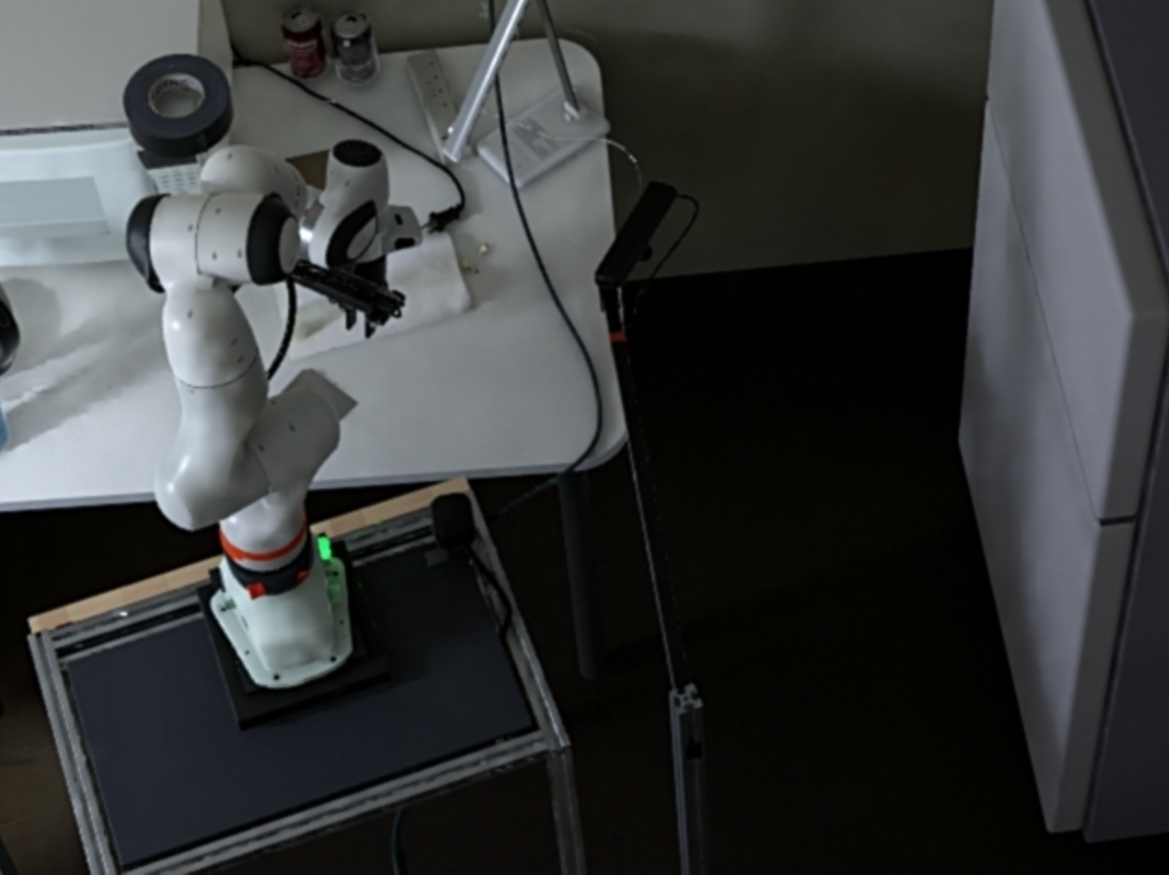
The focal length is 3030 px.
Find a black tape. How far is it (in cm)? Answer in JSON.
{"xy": [158, 136], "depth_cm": 428.1}
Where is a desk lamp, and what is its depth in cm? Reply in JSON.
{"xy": [526, 168], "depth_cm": 463.9}
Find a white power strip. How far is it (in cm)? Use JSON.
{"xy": [426, 77], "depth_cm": 474.0}
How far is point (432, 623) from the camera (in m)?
4.175
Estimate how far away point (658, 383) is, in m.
5.281
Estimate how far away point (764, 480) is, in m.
5.150
